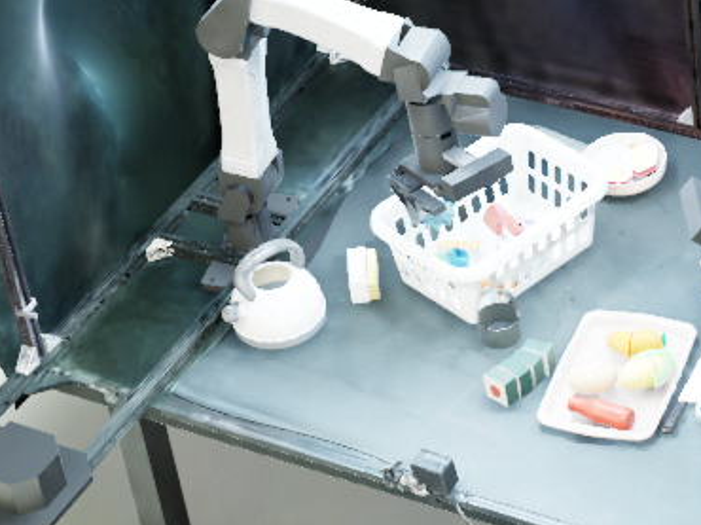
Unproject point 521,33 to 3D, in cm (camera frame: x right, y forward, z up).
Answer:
(24.0, 383.2, 32.0)

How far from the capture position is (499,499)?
326.4 cm

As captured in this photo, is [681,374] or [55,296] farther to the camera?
[55,296]

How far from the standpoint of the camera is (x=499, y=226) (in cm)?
358.5

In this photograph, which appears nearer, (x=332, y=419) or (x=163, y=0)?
(x=332, y=419)

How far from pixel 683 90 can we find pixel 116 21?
2.539 feet

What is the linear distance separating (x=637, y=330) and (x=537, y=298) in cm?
18.3

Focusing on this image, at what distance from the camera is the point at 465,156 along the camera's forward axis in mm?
3390

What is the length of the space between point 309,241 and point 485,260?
1.141 feet

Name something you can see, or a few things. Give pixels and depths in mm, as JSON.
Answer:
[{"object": "white plastic basket", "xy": [563, 235], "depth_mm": 3536}, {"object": "white toy kettle", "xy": [283, 292], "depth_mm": 3509}]

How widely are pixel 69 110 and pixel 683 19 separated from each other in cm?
82.4

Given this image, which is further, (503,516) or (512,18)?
(512,18)

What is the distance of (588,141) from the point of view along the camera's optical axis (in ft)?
12.39

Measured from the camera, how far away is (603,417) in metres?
3.31

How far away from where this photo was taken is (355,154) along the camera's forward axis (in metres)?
3.80

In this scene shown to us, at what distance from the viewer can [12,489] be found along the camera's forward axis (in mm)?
3294

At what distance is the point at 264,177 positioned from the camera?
11.728 feet

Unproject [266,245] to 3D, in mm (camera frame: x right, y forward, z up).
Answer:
(-107, 3502, 22)
